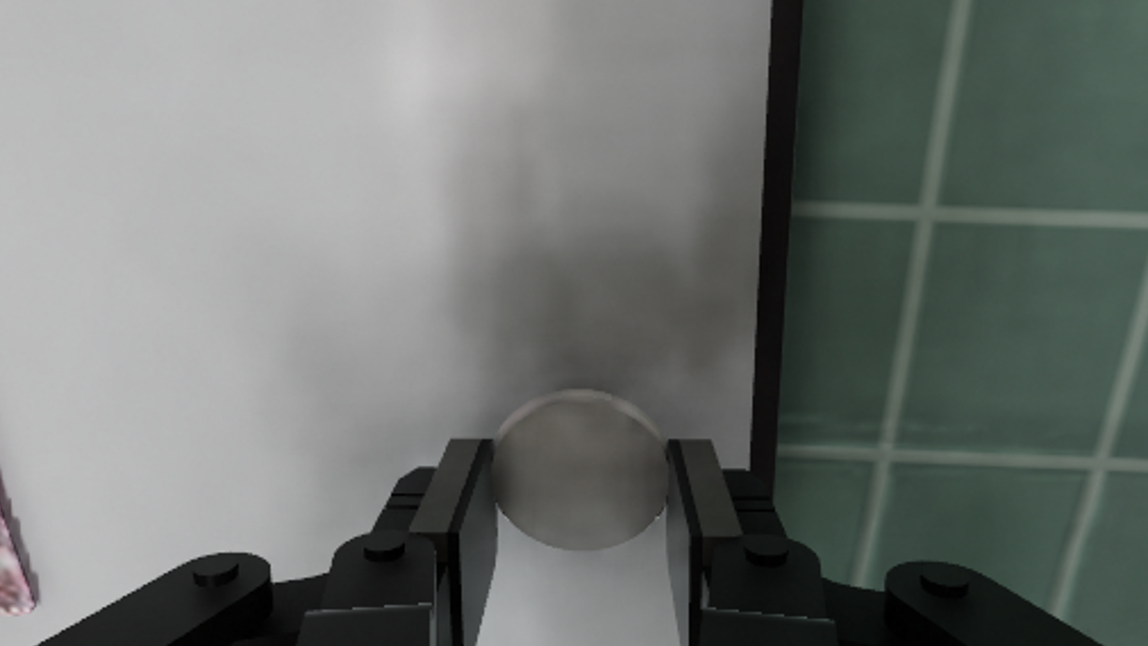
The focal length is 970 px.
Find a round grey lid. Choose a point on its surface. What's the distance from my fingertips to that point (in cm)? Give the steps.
Where the fingertips would meet: pixel (580, 512), depth ≈ 15.2 cm
Round grey lid: pixel (553, 442), depth ≈ 15.0 cm
Ahead = object depth - fingertip depth = 15.0 - 15.2 = -0.2 cm
Right of the fingertips ≈ -0.4 cm
Down from the fingertips ≈ -1.1 cm
Total distance = √(ahead² + right² + down²) = √((-0.2)² + (-0.4)² + (-1.1)²) = 1.2 cm
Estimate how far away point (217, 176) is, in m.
0.160
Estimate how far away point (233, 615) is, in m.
0.104
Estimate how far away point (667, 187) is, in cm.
15.7
